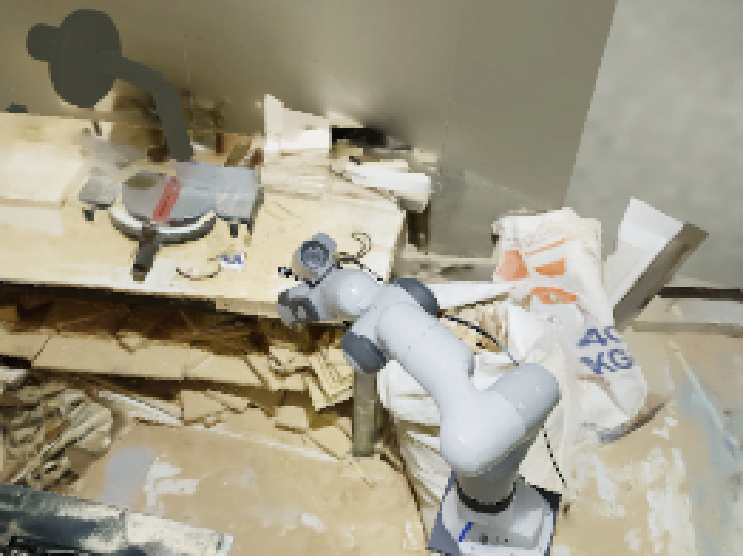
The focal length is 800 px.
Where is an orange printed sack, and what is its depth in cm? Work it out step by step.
Location: (551, 251)
Edges: (536, 215), (599, 433)
Size in the image = √((599 - 536)² + (433 - 215)²) = 227 px
True size ≈ 76.0 cm
Distance = focal length × true size / size in the image = 800 × 76.0 / 227 = 267.8 cm
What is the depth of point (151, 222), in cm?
219.2
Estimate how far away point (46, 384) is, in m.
2.630
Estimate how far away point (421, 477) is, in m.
2.361
